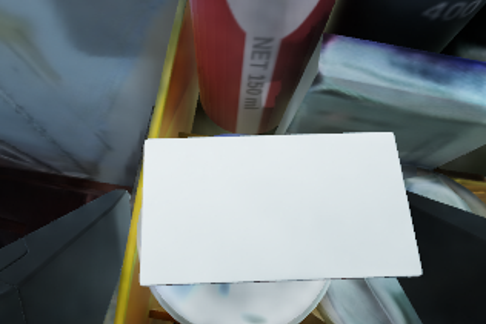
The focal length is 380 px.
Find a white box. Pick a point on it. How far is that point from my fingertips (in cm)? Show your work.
Where the fingertips would meet: at (249, 204), depth ≈ 10.8 cm
White box: at (265, 180), depth ≈ 6.3 cm
Ahead = object depth - fingertip depth = 6.3 - 10.8 = -4.5 cm
Right of the fingertips ≈ -0.1 cm
Down from the fingertips ≈ -1.3 cm
Total distance = sqrt(ahead^2 + right^2 + down^2) = sqrt((-4.5)^2 + (-0.1)^2 + (-1.3)^2) = 4.7 cm
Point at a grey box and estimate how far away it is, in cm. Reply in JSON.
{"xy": [443, 91], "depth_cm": 12.9}
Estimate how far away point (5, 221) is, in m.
1.009
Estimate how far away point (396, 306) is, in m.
0.153
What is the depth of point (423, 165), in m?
0.183
